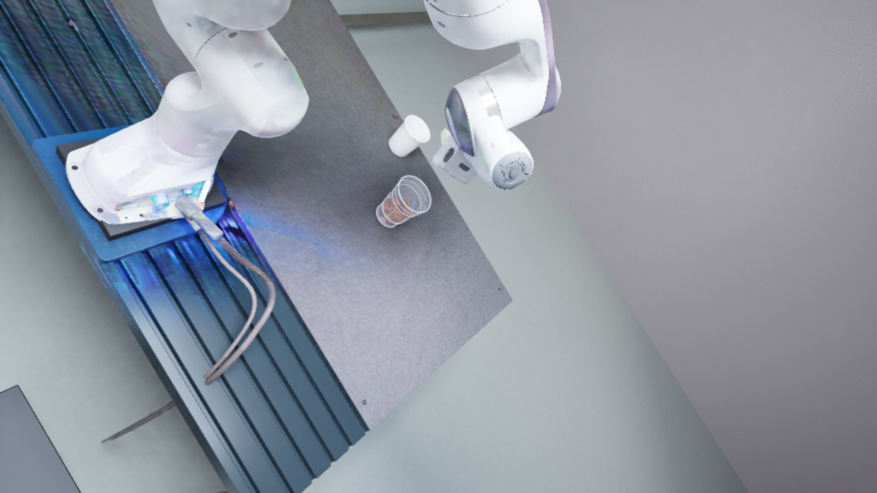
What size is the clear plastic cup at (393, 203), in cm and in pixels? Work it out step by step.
Real span ~ 13.9 cm
Edge pixels: (376, 212), (427, 188)
Span in pixels = sqrt((427 - 376)**2 + (212 - 188)**2) = 56 px
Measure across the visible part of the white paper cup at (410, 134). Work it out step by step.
Real span ~ 11.4 cm
Edge pixels: (393, 152), (423, 122)
Span in pixels = sqrt((423 - 393)**2 + (152 - 122)**2) = 42 px
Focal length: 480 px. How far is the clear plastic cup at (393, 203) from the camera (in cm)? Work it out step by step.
Depth = focal length * real span / span in pixels = 480 * 13.9 / 56 = 119.1 cm
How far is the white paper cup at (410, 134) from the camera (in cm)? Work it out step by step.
Depth = focal length * real span / span in pixels = 480 * 11.4 / 42 = 130.3 cm
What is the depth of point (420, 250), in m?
1.240
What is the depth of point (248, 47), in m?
0.606
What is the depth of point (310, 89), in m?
1.217
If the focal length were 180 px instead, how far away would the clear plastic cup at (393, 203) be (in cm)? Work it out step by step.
Depth = focal length * real span / span in pixels = 180 * 13.9 / 56 = 44.7 cm
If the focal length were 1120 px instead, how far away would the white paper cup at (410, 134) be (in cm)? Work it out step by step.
Depth = focal length * real span / span in pixels = 1120 * 11.4 / 42 = 304.0 cm
